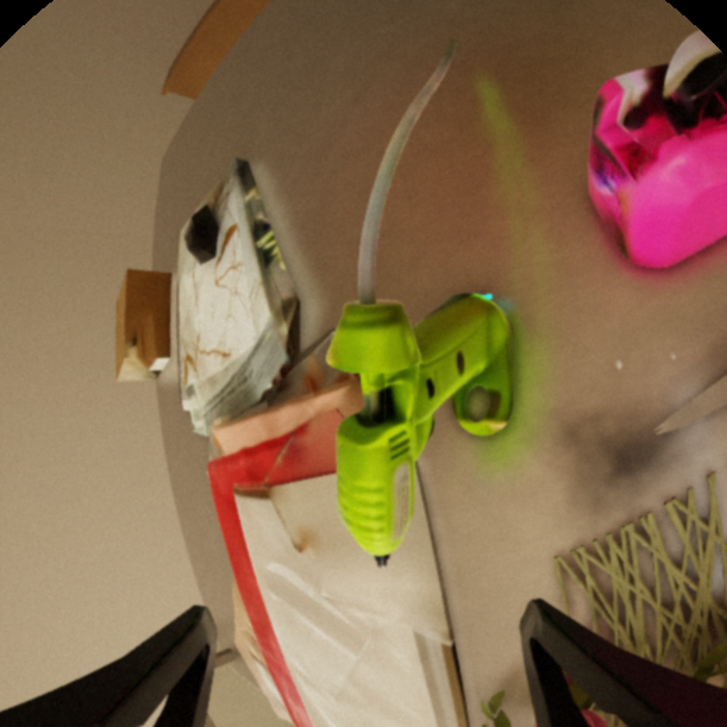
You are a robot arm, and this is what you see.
| the brown box @ (139, 305)–the black faceted block @ (206, 224) distance | 32 centimeters. |
| the artificial flowers @ (701, 565) to the surface at (455, 485) dist | 20 centimeters. |
| line length the green glue gun @ (387, 432) to the surface at (313, 102) | 48 centimeters. |
| the green glue gun @ (387, 432) depth | 15 centimeters. |
| which farther the artificial flowers @ (701, 565) vs the black faceted block @ (206, 224) | The black faceted block. |
| the surface at (313, 102) camera depth | 39 centimeters. |
| farther item, the surface at (467, 545) vs the brown box @ (139, 305) | The brown box @ (139, 305). |
